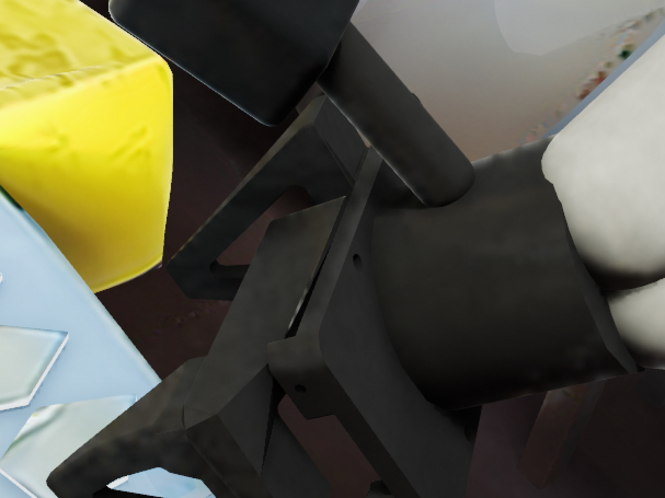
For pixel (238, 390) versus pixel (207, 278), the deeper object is pixel (207, 278).
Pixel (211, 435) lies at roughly 21 cm from the camera.
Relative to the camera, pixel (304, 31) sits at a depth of 21 cm.
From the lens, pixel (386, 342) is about 24 cm away.
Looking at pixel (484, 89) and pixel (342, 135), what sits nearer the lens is pixel (342, 135).
